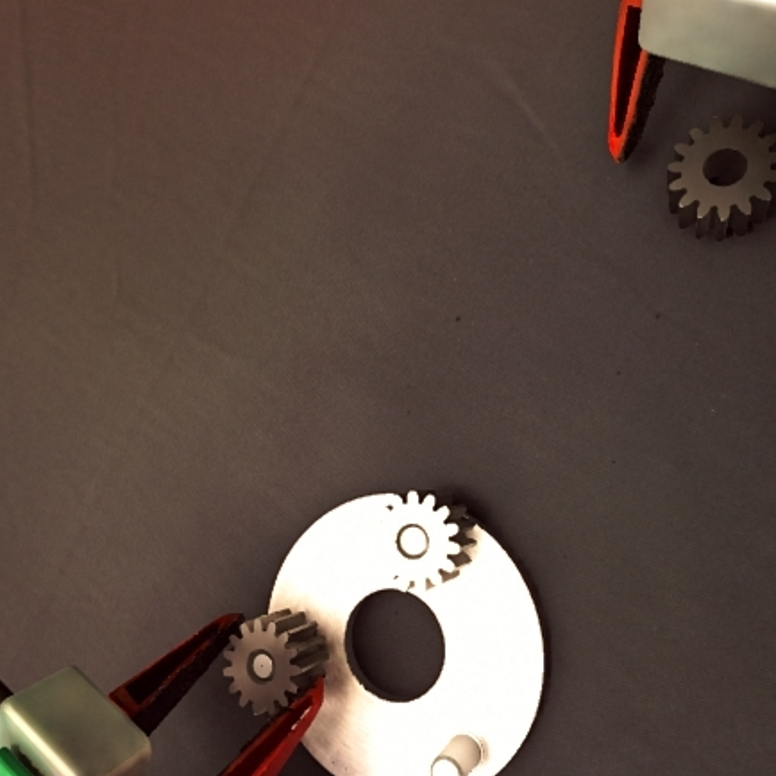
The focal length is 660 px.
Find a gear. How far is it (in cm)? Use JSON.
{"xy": [295, 662], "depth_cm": 29.5}
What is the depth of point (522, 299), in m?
0.305
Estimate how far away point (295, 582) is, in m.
0.324
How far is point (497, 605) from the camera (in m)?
0.288
